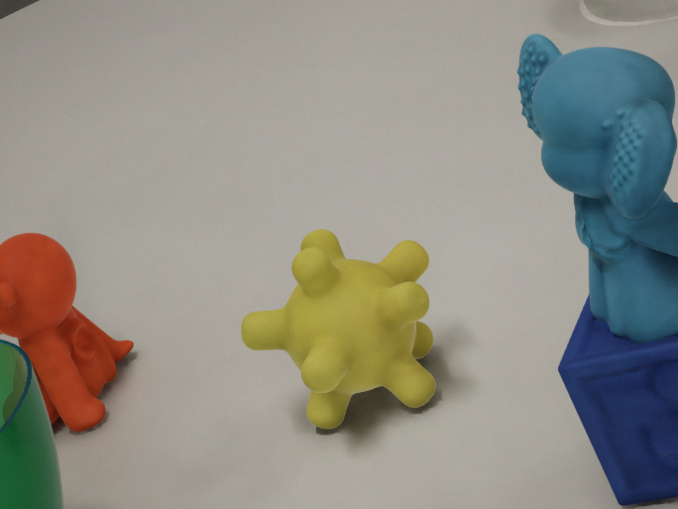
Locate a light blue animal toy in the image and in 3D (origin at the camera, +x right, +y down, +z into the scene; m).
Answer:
(583, 118), at (0.069, -0.039, 0.582)

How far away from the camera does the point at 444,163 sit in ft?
3.12

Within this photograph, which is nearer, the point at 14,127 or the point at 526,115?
the point at 526,115

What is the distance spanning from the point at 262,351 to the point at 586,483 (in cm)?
22.5

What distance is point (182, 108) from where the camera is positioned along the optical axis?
47.05 inches

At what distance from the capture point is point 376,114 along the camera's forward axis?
104.7 cm

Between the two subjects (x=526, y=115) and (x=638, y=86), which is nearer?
(x=638, y=86)

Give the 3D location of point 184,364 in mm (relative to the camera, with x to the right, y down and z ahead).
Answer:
(-65, 47, 871)

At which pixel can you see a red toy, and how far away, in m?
(33, 307), 0.841 m

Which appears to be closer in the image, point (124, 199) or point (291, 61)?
point (124, 199)

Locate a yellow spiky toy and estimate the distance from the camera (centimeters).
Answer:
[334, 340], 73.2 centimeters

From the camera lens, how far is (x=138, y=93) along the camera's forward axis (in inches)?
49.64

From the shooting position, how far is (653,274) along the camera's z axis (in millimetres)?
600

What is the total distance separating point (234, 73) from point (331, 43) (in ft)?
0.21

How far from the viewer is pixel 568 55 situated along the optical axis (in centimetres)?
59.9

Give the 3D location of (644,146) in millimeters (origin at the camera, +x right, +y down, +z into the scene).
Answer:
(84, -30, 566)

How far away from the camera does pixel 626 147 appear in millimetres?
572

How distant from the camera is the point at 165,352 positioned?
89.1 centimetres

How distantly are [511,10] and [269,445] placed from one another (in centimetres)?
40.6

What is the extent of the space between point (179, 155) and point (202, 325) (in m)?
0.24
